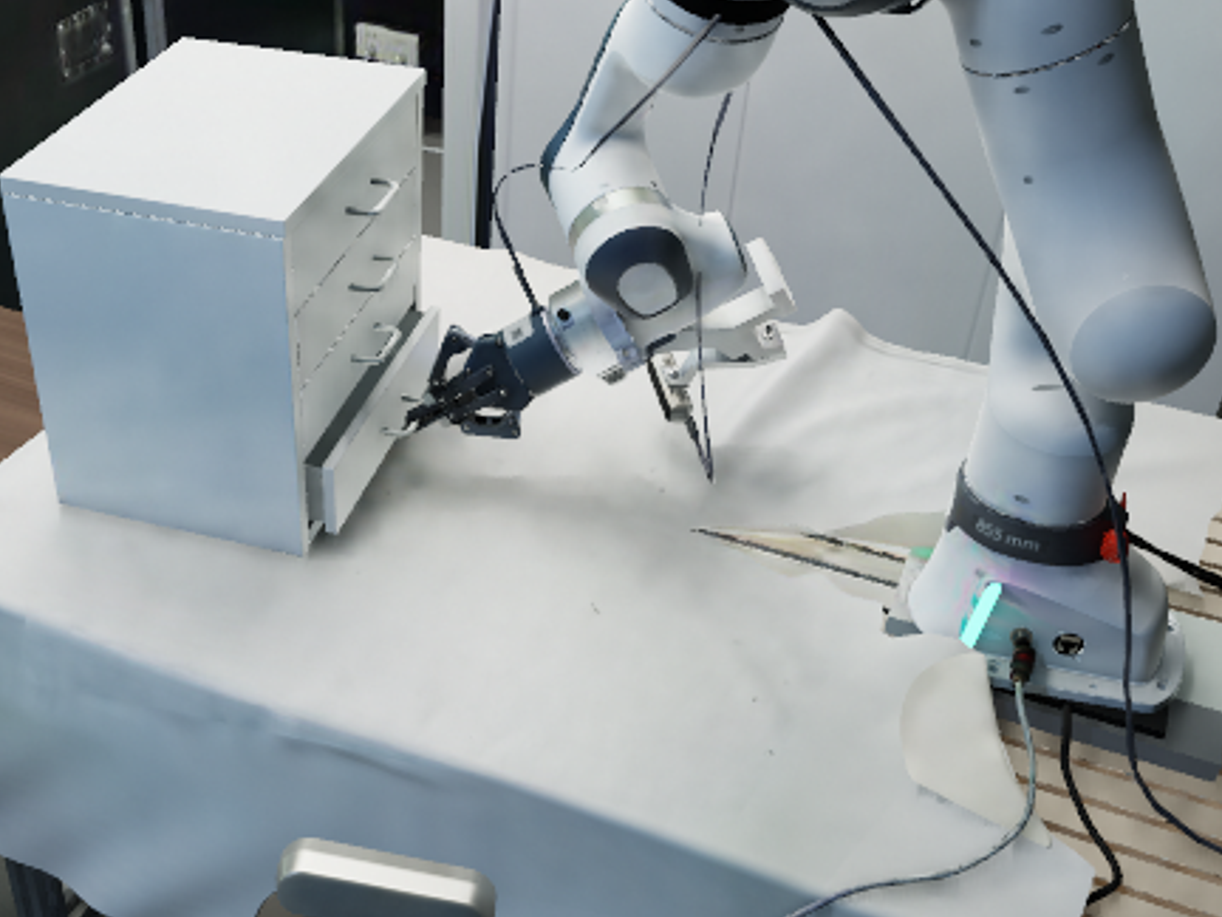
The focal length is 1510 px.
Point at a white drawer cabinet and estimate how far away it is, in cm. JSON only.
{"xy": [190, 315], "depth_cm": 128.5}
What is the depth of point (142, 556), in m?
1.411
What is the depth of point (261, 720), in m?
1.268
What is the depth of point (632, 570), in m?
1.398
